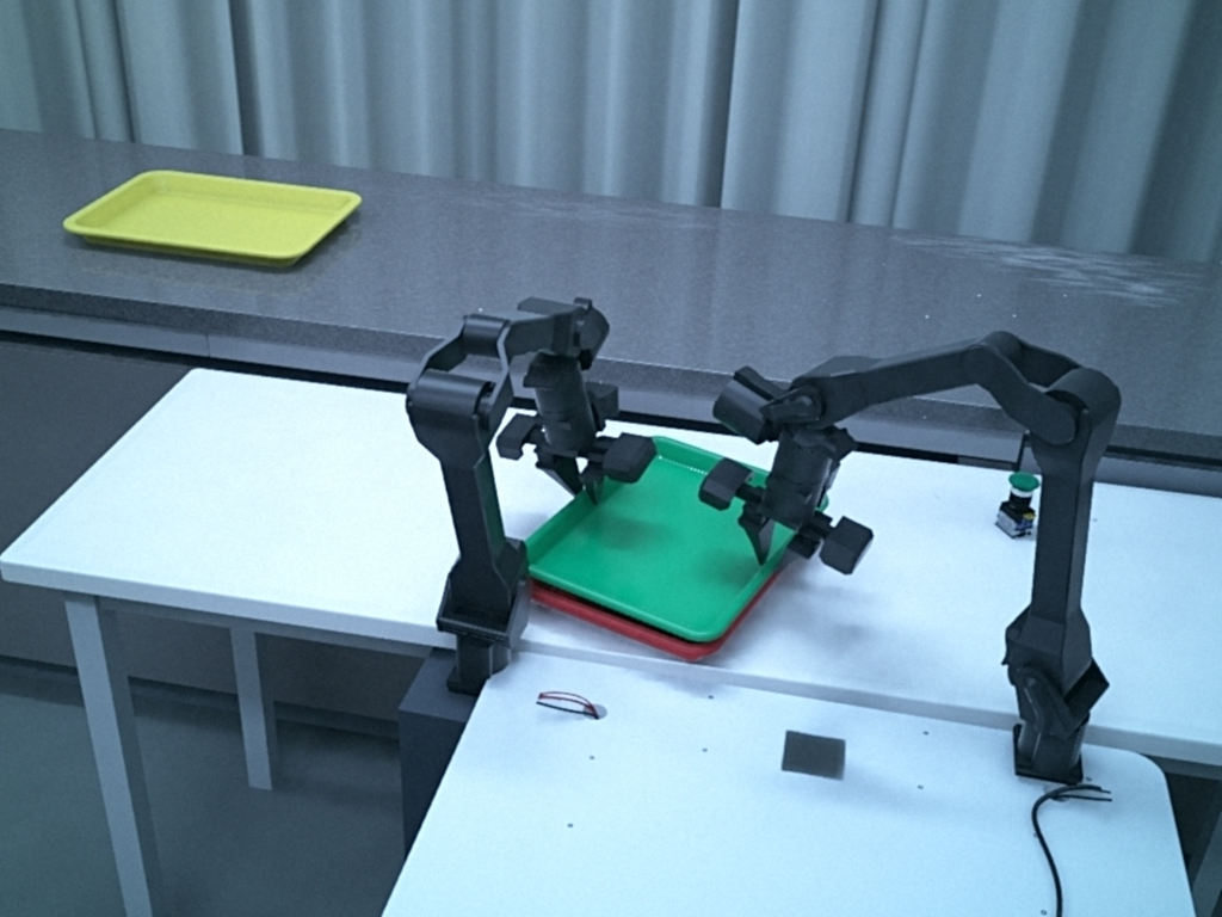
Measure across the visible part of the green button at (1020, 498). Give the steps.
Real size ≈ 8.3 cm
Edges: (1010, 537), (1027, 473)
Apparent size = sqrt((1027 - 1010)^2 + (537 - 473)^2) = 66 px
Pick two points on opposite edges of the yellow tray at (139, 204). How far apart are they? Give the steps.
Real size ≈ 40.3 cm
Edges: (91, 203), (330, 231)
Apparent size = sqrt((330 - 91)^2 + (231 - 203)^2) = 241 px
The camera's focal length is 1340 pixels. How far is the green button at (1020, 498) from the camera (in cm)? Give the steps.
Depth = focal length * real size / apparent size = 1340 * 8.3 / 66 = 168.5 cm
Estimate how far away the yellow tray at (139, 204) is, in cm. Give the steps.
Depth = focal length * real size / apparent size = 1340 * 40.3 / 241 = 224.1 cm
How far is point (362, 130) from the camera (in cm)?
251.4
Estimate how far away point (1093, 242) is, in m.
2.332
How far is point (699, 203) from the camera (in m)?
2.449
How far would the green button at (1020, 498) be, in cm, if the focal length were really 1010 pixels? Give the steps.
Depth = focal length * real size / apparent size = 1010 * 8.3 / 66 = 127.0 cm
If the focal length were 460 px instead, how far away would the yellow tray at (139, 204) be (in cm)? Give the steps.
Depth = focal length * real size / apparent size = 460 * 40.3 / 241 = 76.9 cm
